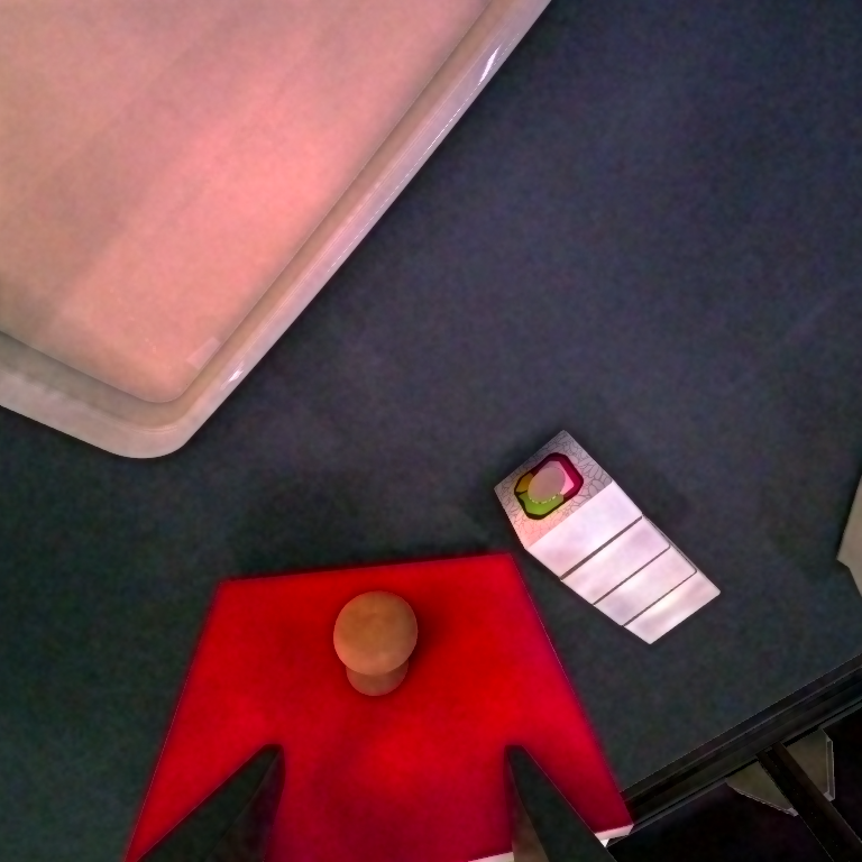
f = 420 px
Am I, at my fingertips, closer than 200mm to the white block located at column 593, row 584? yes
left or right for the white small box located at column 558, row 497 My answer: right.
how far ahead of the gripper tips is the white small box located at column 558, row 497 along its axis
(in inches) Something like 2.5in.
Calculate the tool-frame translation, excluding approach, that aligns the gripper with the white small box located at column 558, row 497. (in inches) It's 2.1in right and 1.5in up.
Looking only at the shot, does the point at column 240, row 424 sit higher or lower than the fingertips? In the shot, the point at column 240, row 424 appears higher than the fingertips.
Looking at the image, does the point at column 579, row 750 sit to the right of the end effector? yes
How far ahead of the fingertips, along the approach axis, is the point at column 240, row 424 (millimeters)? 66mm forward.
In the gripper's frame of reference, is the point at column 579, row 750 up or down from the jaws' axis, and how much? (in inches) Move the gripper 0.6in down.
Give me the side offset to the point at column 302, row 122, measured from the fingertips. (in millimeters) Something like 25mm left.
